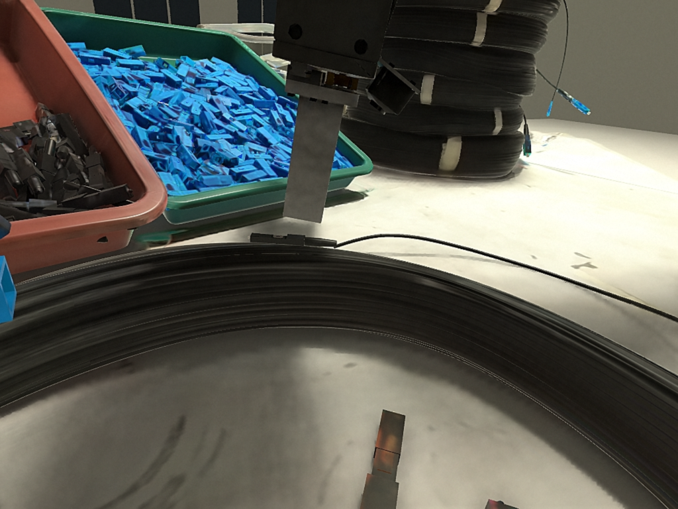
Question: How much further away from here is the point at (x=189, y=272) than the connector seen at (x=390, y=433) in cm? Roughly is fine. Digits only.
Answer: 3

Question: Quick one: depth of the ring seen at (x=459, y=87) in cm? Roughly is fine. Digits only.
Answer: 46

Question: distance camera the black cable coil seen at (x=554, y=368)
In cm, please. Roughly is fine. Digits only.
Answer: 14

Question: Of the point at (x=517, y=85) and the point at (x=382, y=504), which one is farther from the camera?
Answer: point at (x=517, y=85)

